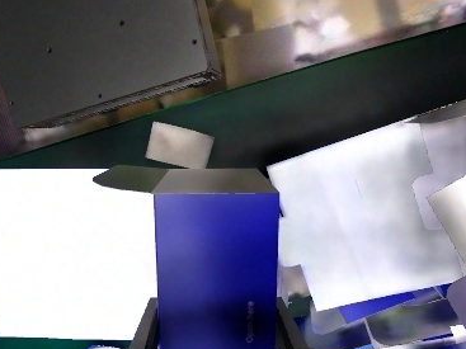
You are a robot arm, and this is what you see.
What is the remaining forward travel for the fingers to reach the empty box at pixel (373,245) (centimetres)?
About 7.7 cm, forward only.

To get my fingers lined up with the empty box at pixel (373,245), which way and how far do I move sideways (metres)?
0.121 m right, roughly.

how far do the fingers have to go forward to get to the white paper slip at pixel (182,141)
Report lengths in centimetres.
19.2 cm forward.

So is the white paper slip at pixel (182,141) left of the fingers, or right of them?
Looks like left.

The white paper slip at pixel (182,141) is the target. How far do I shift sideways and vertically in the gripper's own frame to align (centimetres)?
The gripper should go 2.9 cm left and 7.7 cm up.

